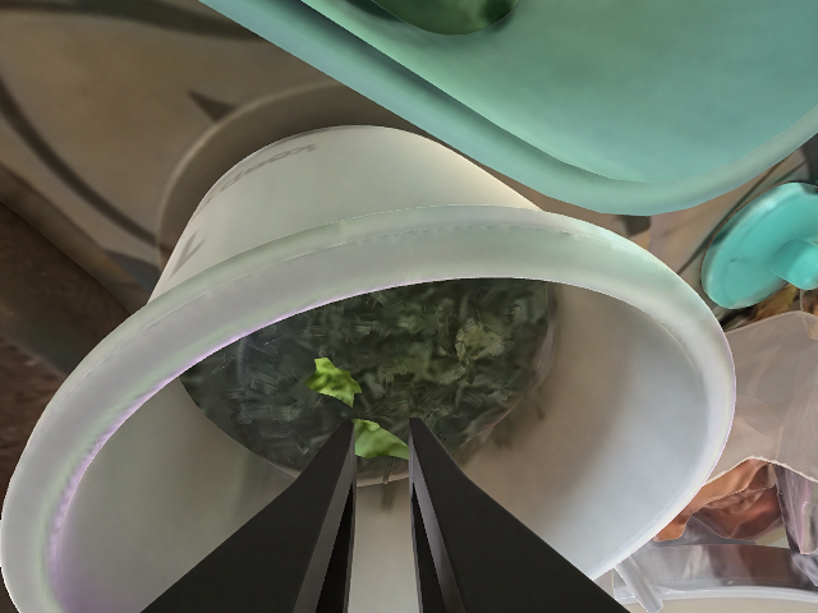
Must the jaws be moved left so they line up with the teal lid?
Answer: no
Along the gripper's axis, how far is the teal lid ahead of the jaws?
Answer: I'd say 4.2 inches.
